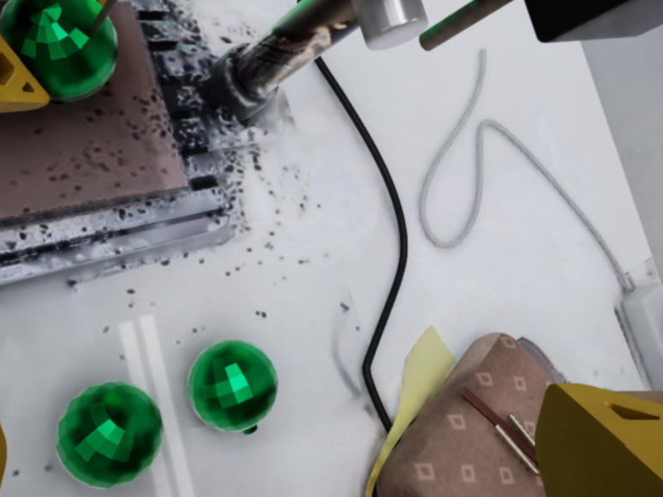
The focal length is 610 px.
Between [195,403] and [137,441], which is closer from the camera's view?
[137,441]

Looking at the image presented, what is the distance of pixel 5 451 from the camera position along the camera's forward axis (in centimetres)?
9.3

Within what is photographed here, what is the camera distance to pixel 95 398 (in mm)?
280

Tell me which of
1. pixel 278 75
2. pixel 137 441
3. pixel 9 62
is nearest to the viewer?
pixel 9 62

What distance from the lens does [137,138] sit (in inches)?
12.95

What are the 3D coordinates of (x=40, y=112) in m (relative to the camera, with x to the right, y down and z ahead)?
(-0.148, -0.069, 0.298)

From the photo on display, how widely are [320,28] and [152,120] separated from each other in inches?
4.24

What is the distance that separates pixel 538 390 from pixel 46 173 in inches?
15.08

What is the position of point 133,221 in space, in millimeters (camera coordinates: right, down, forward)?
(-110, -15, 330)

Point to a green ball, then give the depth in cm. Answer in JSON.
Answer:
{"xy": [93, 446], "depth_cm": 26.9}

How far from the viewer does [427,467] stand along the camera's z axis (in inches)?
15.47

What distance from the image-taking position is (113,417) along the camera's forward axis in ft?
0.900

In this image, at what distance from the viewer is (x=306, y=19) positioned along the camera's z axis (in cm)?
30.8

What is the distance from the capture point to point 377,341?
0.441m

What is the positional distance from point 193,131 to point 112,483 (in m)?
0.203

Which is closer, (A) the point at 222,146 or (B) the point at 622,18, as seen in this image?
(B) the point at 622,18

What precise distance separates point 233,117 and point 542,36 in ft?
0.797

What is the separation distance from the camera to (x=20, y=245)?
29.1 cm
